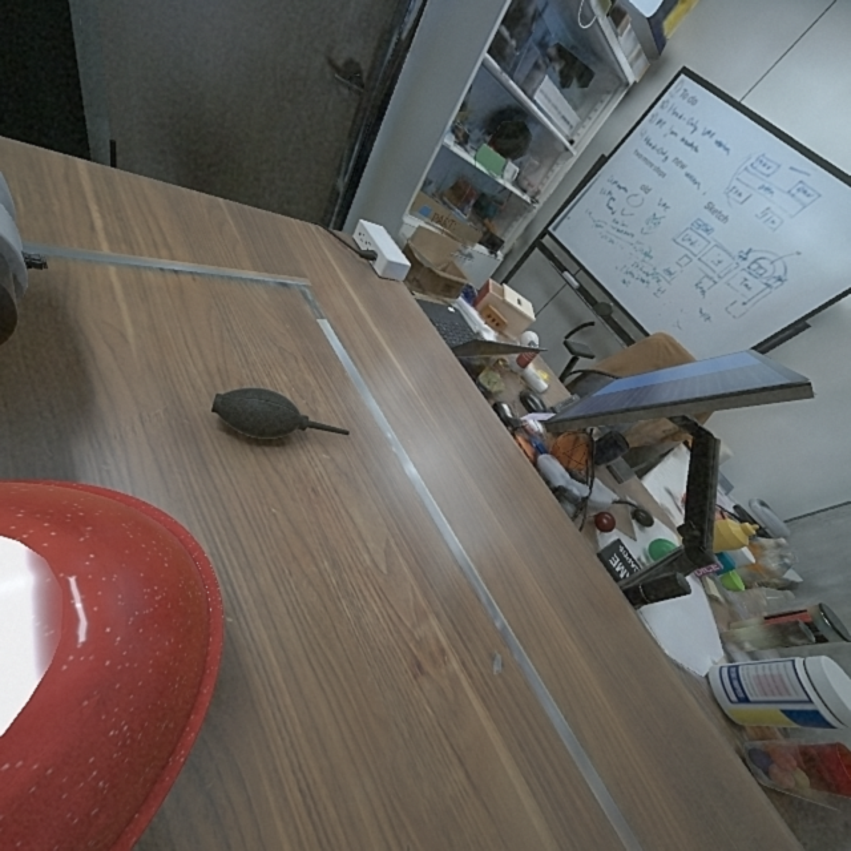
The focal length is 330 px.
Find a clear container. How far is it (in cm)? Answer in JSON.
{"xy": [798, 759], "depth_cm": 59.7}
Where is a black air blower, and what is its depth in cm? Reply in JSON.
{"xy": [271, 411], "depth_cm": 33.5}
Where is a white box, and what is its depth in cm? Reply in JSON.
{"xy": [367, 233], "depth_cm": 72.4}
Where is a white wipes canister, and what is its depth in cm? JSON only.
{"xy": [797, 686], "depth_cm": 62.1}
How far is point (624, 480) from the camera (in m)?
1.047
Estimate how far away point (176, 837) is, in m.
0.196
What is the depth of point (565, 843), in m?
0.298
